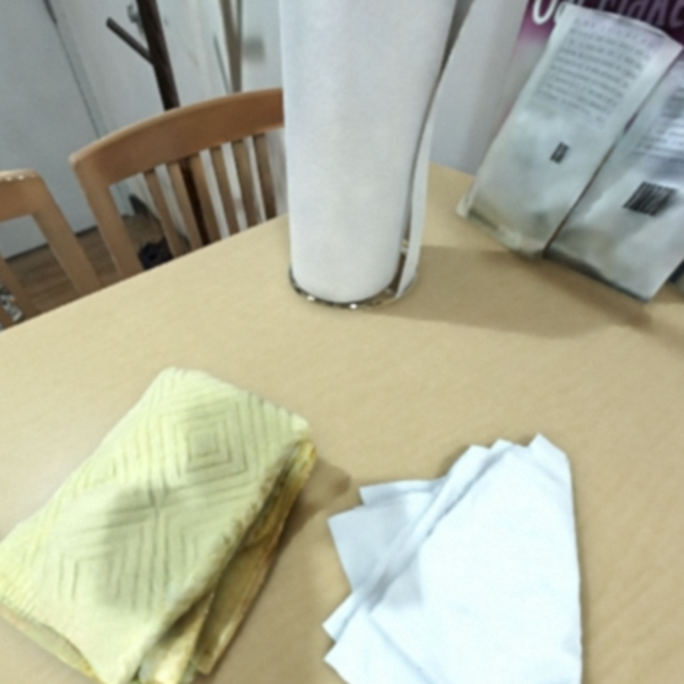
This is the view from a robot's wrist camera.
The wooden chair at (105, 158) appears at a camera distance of 600 millimetres.
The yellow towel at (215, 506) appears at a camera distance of 232 millimetres.
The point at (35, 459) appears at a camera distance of 279 millimetres.
